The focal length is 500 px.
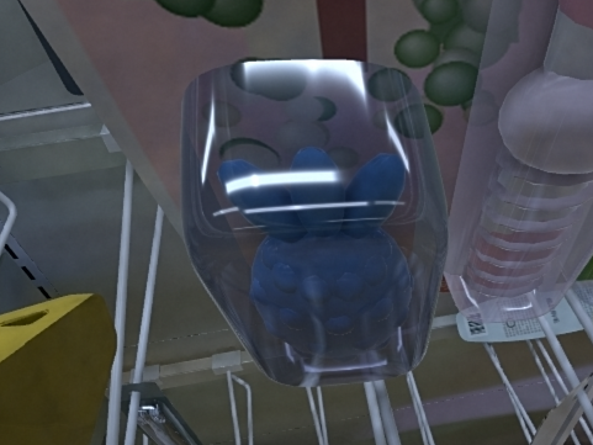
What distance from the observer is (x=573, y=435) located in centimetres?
51.9

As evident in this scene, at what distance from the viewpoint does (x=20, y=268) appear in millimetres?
454

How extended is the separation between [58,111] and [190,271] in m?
0.195

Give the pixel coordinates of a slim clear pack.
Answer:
(176, 438)

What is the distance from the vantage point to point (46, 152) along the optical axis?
339 mm

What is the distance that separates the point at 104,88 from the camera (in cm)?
6.3

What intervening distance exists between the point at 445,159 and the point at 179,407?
0.680 metres

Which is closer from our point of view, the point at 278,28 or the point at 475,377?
the point at 278,28

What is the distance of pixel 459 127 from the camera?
0.073 metres

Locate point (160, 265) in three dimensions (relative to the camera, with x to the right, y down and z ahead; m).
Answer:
(-0.122, 0.038, 0.472)

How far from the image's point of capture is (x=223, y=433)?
30.21 inches

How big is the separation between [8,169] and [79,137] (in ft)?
0.184

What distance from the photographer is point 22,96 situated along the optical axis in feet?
1.089

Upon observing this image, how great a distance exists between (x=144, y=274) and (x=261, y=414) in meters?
0.353

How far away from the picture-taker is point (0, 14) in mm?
291

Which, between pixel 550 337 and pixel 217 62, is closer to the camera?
pixel 217 62

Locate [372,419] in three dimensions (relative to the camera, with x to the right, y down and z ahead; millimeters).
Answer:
(36, 90, 236)

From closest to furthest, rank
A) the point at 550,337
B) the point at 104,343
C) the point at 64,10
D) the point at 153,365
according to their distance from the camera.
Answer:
the point at 64,10
the point at 104,343
the point at 550,337
the point at 153,365
